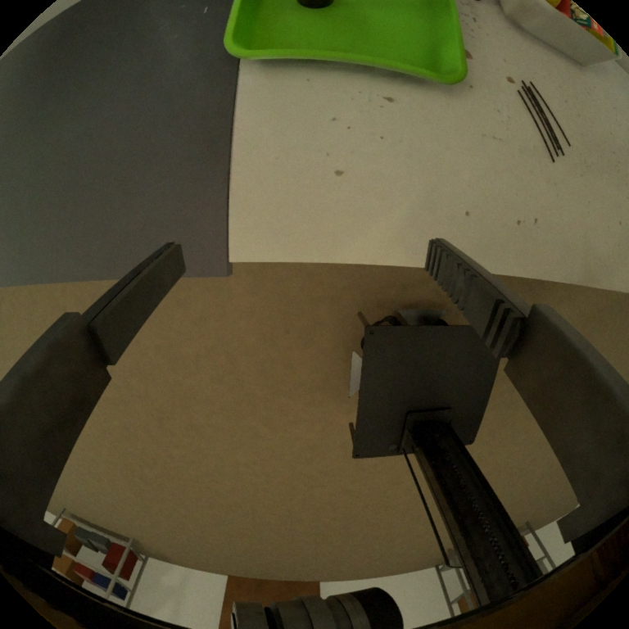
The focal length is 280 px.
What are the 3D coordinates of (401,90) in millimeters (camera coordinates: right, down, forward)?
(105, -271, 251)

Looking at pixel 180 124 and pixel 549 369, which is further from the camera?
pixel 180 124

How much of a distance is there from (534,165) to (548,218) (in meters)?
0.080

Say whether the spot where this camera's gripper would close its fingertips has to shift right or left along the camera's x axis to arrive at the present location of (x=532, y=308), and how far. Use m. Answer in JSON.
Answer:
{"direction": "right", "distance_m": 0.051}

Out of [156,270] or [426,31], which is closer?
[156,270]

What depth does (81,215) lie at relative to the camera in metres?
0.280

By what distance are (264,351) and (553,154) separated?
1.112 m

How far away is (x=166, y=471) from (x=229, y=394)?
31.35 inches

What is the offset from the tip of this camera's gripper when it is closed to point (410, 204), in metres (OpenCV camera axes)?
(0.114, -0.104, 0.195)

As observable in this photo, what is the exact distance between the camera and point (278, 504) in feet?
4.667

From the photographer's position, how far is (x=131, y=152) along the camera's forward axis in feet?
0.860

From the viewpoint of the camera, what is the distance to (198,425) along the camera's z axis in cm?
124.2

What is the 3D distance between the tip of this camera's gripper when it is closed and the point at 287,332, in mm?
1026

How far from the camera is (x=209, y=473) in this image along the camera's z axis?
4.406 feet

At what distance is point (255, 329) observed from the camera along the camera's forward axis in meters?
1.108

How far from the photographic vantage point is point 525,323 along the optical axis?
0.051m

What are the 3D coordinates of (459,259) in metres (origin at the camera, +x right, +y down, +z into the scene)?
(0.045, -0.017, 0.079)

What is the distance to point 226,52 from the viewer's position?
0.230 meters

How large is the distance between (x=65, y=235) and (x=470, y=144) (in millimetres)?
572

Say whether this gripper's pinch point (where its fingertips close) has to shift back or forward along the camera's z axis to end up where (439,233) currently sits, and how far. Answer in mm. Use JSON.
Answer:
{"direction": "forward", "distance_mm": 204}

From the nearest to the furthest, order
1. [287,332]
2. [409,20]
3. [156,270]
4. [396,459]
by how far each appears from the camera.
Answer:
[156,270], [409,20], [287,332], [396,459]

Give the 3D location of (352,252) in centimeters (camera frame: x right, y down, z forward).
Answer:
(4.3, -6.9, 30.8)

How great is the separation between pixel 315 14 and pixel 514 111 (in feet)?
0.991

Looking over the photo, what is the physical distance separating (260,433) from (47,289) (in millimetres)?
1401

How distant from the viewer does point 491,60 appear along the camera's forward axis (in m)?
0.226

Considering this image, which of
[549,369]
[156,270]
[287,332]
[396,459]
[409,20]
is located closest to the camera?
[549,369]

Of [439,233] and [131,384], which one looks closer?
[439,233]
